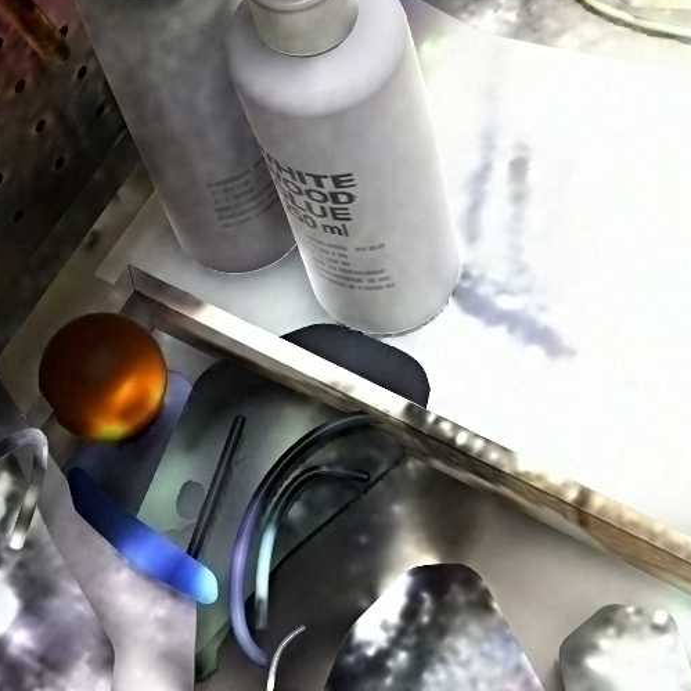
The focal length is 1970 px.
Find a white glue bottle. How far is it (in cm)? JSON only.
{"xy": [320, 151], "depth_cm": 55.6}
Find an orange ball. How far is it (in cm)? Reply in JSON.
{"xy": [94, 369], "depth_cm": 62.2}
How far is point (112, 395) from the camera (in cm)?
62.2
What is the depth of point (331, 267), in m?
0.623
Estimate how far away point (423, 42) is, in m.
0.718
